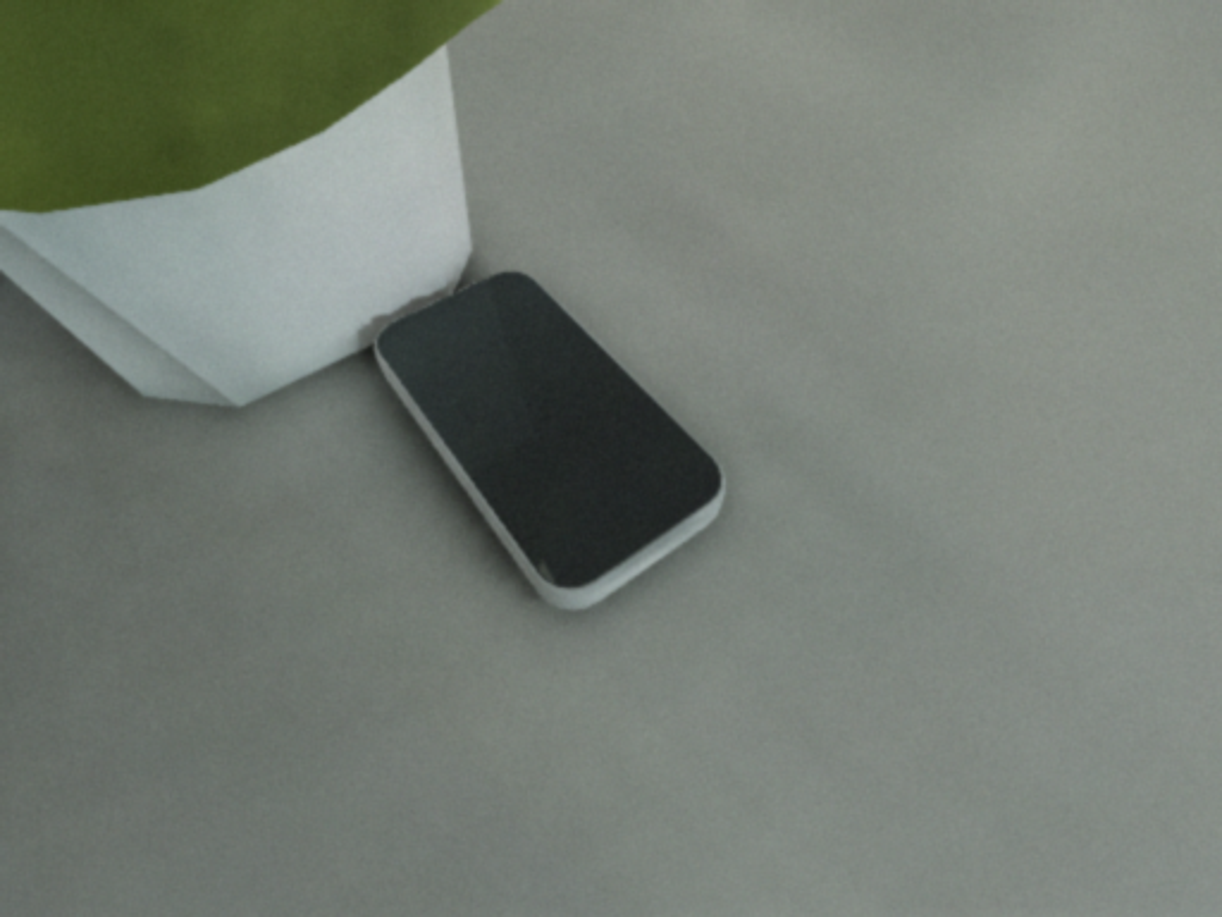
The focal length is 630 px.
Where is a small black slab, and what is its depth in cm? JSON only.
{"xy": [640, 493], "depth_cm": 17.6}
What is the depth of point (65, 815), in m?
0.146
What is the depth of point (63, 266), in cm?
15.5
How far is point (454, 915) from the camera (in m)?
0.135
